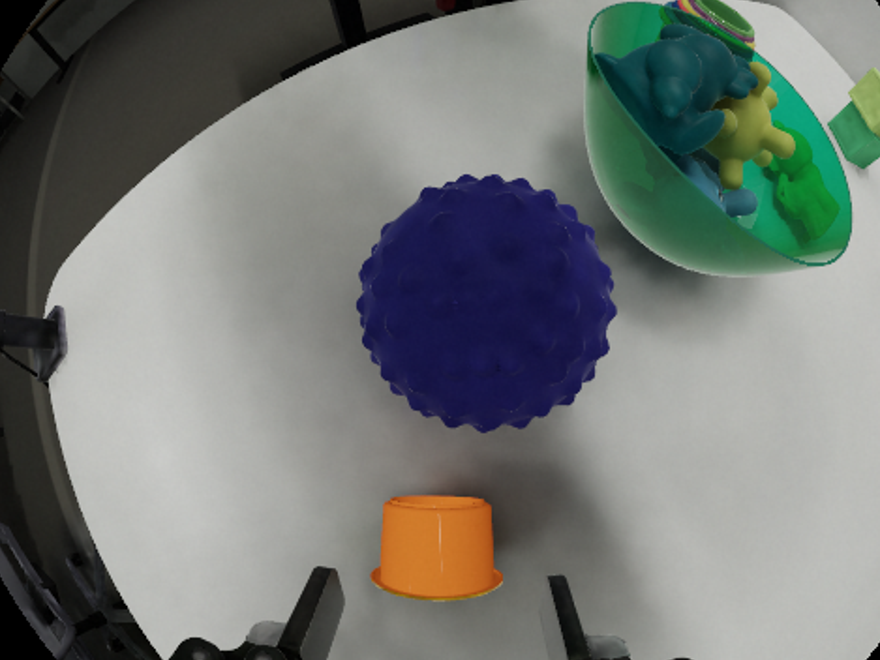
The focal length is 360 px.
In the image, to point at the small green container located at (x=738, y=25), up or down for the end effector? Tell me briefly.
Go up to aim at the small green container located at (x=738, y=25).
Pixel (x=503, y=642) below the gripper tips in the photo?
Yes.
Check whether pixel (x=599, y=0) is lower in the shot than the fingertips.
No.
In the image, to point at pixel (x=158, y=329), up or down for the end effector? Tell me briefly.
Go up to aim at pixel (x=158, y=329).
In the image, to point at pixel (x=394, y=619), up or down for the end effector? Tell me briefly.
Go down to aim at pixel (x=394, y=619).
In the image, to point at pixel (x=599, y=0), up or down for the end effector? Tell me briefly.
Go up to aim at pixel (x=599, y=0).
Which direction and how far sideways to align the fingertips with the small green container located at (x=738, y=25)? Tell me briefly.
My estimate is 22 cm to the right.
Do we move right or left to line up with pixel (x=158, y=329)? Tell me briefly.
I'd say left.
